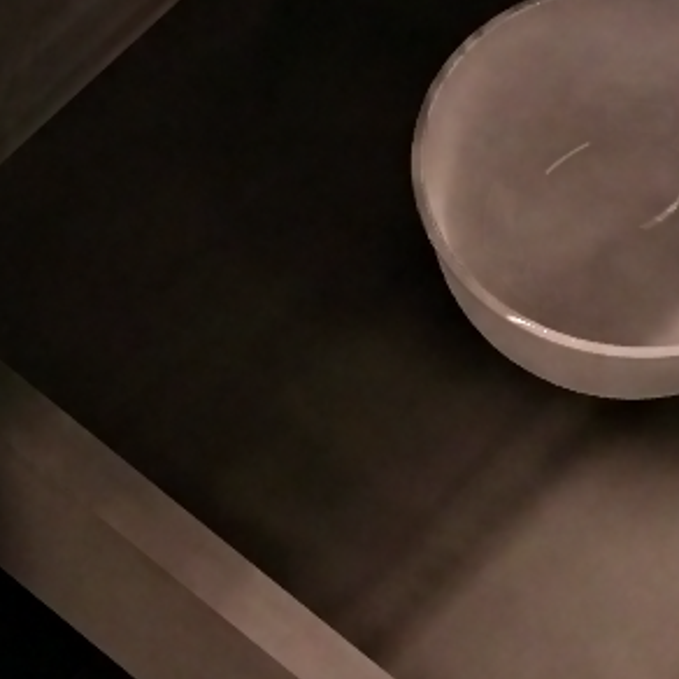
Judging by eye, the bowl at (663, 156) is 1.3 m from the camera.
From where the picture was taken, point (354, 673) is about 1.1 m away.
A straight line from the bowl at (663, 156) to point (354, 673) would be 0.2 m long.
In this image, the depth of point (305, 296) is roughly 1.3 m.
